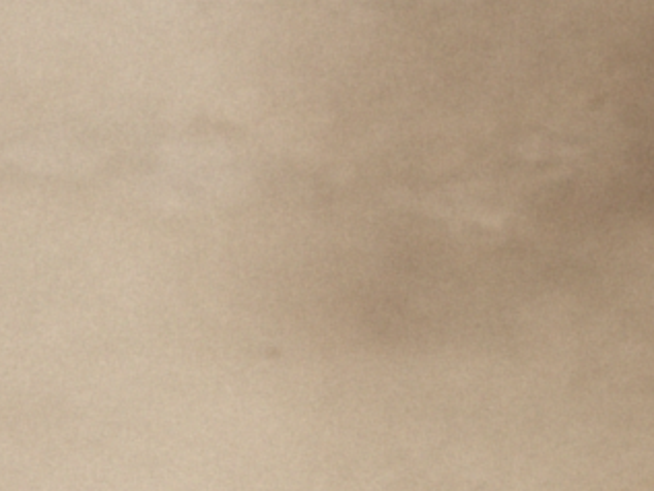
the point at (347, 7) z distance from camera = 187 mm.
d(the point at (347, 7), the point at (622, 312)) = 58 mm.
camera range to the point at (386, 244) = 209 mm.
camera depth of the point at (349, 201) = 205 mm.
